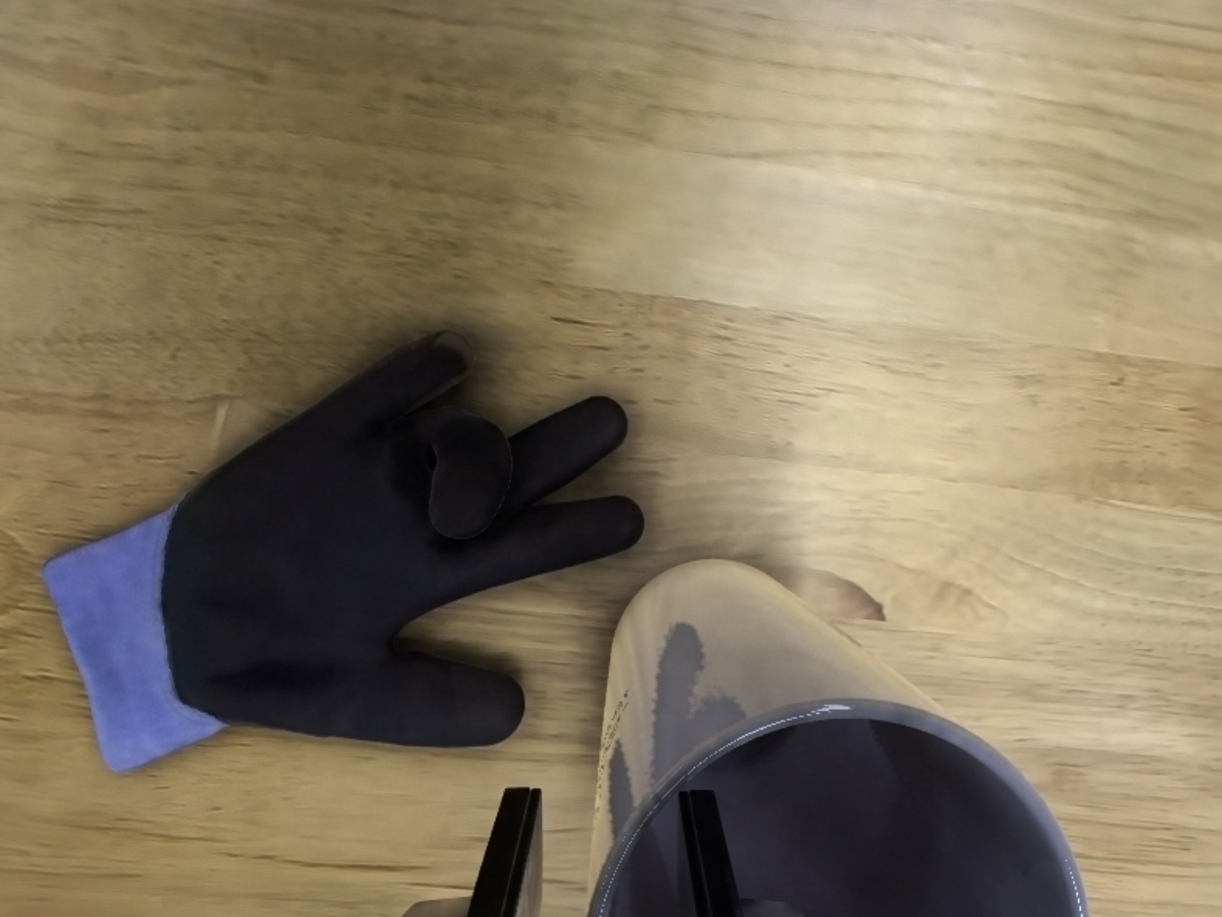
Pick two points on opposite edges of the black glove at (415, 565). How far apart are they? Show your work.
True size ≈ 19.2 cm
Opposite edges: (102, 755), (624, 439)
Size in pixels = sqrt((624 - 102)^2 + (755 - 439)^2) = 610 px
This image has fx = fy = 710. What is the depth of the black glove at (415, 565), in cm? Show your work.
Depth = focal length * true size / size in pixels = 710 * 19.2 / 610 = 22.3 cm
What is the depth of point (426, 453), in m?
0.230
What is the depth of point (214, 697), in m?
0.221
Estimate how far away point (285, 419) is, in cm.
23.7
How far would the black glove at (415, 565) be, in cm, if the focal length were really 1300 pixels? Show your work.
Depth = focal length * true size / size in pixels = 1300 * 19.2 / 610 = 40.9 cm
